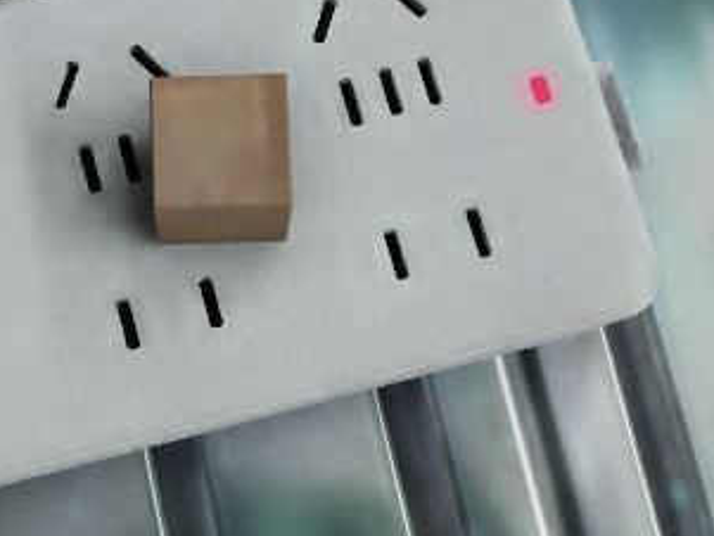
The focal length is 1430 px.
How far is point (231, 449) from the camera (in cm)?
24.1
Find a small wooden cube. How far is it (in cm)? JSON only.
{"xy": [209, 181], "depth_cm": 19.8}
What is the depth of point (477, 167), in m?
0.219
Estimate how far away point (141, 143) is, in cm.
22.0
